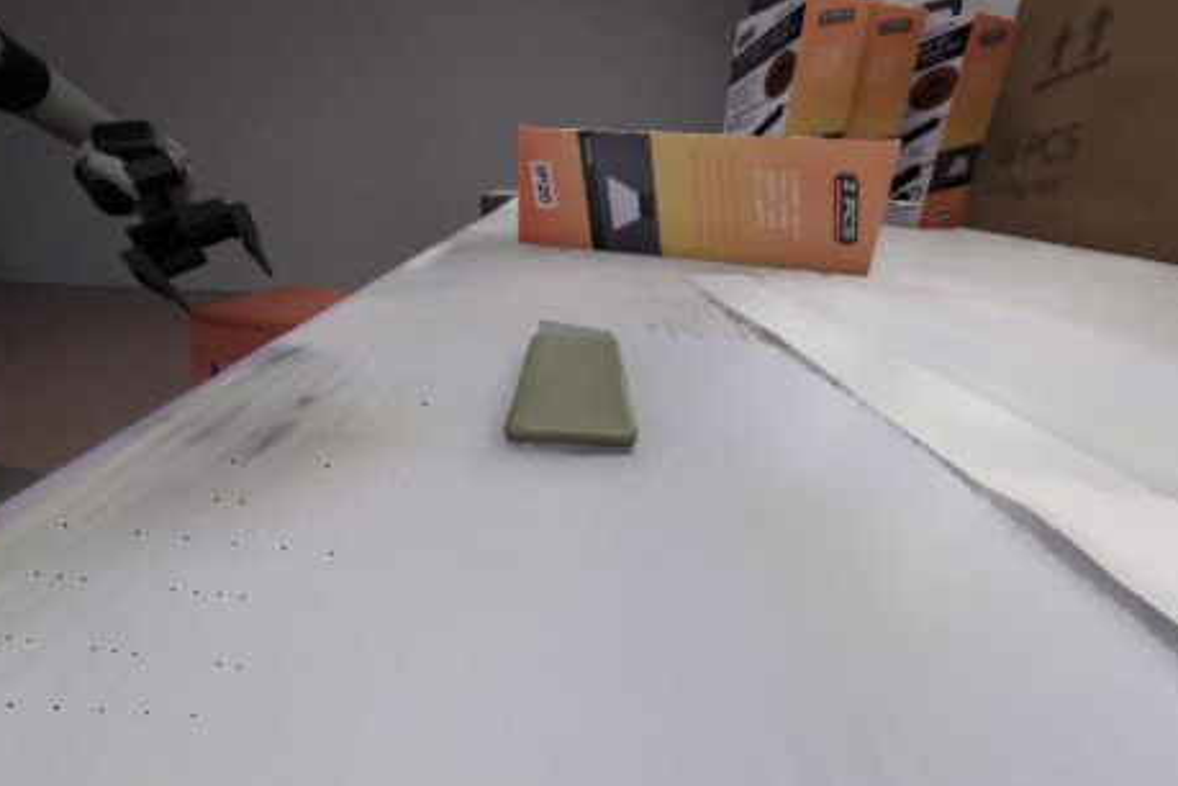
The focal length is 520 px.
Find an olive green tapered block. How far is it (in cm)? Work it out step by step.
Position in the image: (589, 368)
Endpoints: (518, 380), (625, 384)
Apparent size = √((625 − 518)² + (384 − 380)²) = 107 px
Actual size ≈ 1.9 cm
Distance = focal length × actual size ÷ apparent size = 520 × 1.9 ÷ 107 = 9.2 cm
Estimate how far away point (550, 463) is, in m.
0.07
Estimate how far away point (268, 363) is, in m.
0.10
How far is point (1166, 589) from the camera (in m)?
0.05
